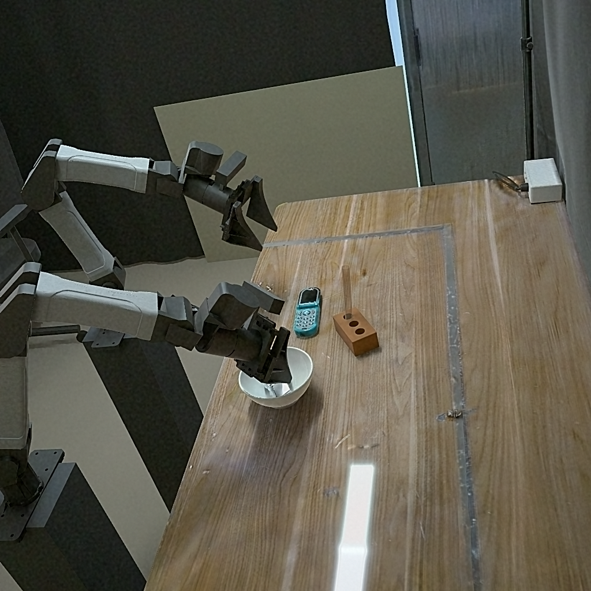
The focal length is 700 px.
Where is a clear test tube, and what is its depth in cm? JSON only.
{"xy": [349, 306], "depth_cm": 139.1}
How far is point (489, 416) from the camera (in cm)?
117.1
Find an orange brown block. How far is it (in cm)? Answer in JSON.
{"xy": [353, 328], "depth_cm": 137.8}
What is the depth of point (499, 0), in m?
2.669
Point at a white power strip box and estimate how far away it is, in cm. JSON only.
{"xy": [538, 187], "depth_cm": 163.7}
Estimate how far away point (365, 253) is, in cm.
165.5
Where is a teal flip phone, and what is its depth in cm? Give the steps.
Position in the image: (305, 328)
Edges: (296, 310), (319, 313)
Size in the image = √((319 − 296)² + (313 − 310)²) = 23 px
True size ≈ 5.2 cm
Distance from the camera = focal length × true size ÷ size in the image = 700 × 5.2 ÷ 23 = 158.3 cm
